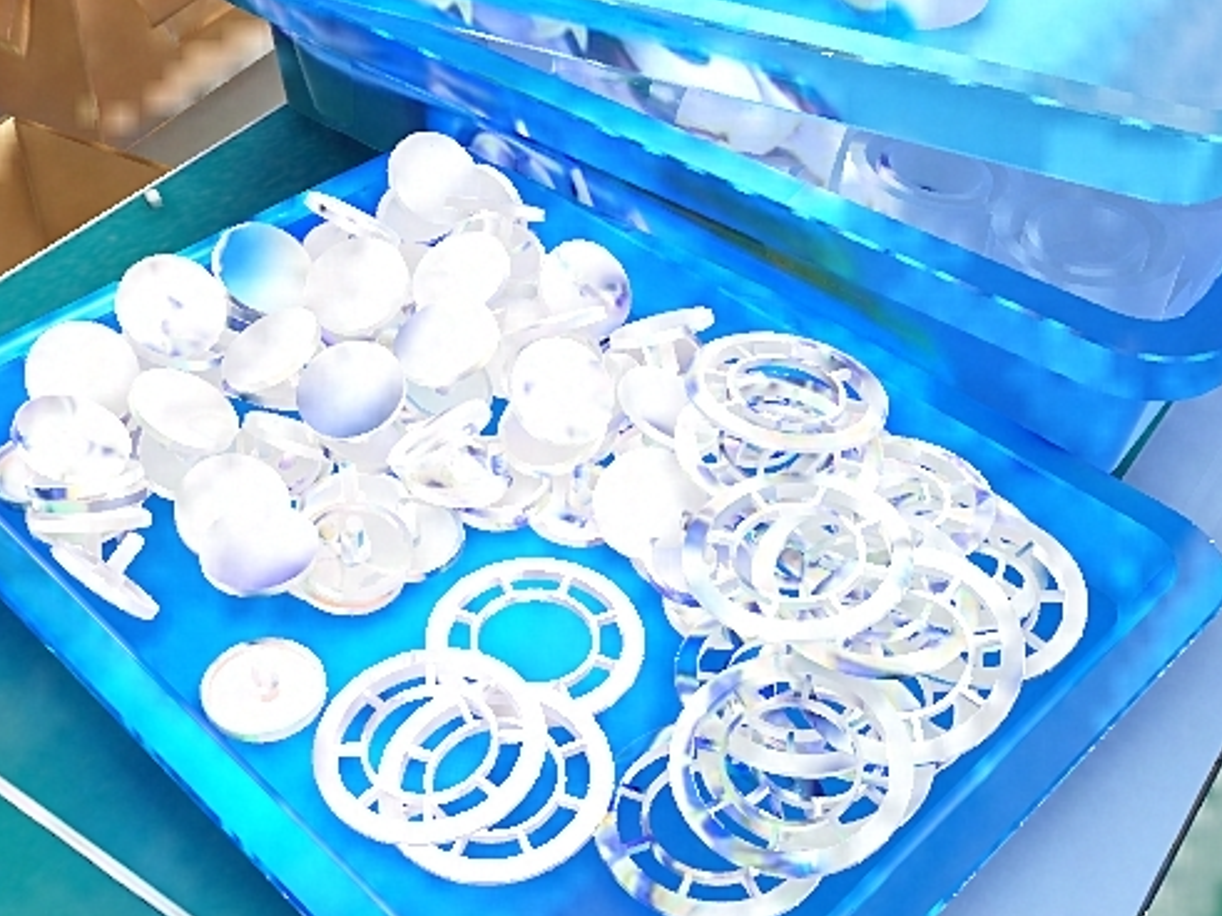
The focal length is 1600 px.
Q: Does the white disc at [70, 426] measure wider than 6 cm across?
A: No.
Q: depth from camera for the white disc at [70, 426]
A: 44.4 cm.
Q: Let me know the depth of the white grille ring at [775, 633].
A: 39.3 cm.
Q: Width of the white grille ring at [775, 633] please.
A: 5.9 cm.
